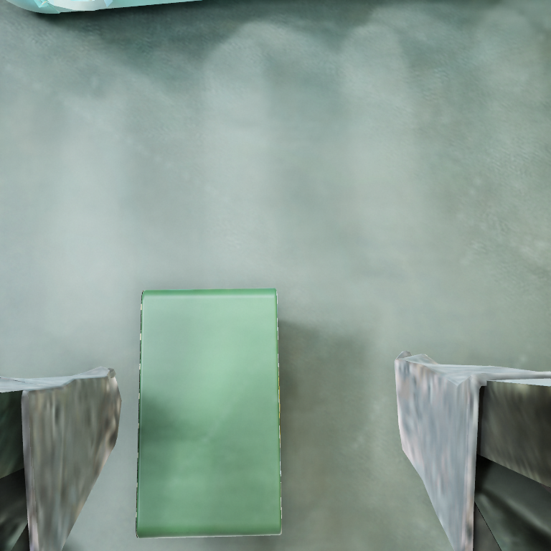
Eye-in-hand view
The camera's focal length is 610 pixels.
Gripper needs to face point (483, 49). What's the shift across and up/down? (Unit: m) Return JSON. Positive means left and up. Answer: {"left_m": -0.053, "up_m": 0.056}
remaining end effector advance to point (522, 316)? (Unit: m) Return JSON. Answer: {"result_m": 0.034}
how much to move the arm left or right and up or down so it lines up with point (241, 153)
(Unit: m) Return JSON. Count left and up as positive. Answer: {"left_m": 0.005, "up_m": 0.032}
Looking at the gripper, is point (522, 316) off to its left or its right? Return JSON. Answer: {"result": "right"}
